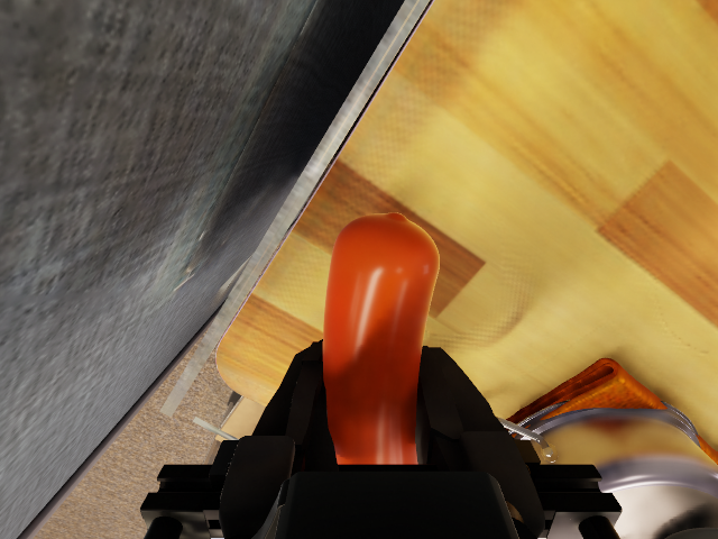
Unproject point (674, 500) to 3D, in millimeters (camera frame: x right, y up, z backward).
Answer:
(112, -82, -126)

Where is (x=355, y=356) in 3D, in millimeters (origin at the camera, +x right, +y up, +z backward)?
(-1, -21, -85)

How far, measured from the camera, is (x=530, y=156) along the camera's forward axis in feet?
0.374

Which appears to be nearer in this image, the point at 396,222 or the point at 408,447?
the point at 396,222

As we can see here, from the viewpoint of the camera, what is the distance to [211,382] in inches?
32.87

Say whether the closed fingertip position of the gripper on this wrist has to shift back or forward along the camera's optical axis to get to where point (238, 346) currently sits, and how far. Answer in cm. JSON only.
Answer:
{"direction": "forward", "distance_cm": 2.8}

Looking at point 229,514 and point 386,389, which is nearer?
point 229,514

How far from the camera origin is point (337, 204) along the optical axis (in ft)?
0.397

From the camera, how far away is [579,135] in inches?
4.38

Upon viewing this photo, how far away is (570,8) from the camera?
0.321ft

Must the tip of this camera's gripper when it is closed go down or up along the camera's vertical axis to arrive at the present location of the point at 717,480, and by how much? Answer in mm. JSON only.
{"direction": "down", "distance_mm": 39}

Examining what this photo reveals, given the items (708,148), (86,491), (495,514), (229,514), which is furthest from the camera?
(86,491)

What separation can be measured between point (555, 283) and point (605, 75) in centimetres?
6.8

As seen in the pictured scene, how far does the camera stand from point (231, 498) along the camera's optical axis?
0.068 meters

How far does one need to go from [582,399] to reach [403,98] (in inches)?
5.22

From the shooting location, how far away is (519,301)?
0.447 ft

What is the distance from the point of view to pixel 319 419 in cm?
8.9

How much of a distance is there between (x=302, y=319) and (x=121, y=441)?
1.067m

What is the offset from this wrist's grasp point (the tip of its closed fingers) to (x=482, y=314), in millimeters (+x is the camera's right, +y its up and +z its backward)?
(45, 16, -21)

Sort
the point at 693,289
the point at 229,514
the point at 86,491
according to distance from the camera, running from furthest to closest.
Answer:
the point at 86,491
the point at 693,289
the point at 229,514

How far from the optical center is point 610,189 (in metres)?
0.118

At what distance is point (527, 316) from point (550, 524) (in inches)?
3.06

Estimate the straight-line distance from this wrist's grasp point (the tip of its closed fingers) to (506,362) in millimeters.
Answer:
66

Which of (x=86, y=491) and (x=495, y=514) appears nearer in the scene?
(x=495, y=514)

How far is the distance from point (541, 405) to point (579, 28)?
138mm

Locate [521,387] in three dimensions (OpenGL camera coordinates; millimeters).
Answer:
(70, -51, -154)

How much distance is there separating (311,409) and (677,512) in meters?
0.144
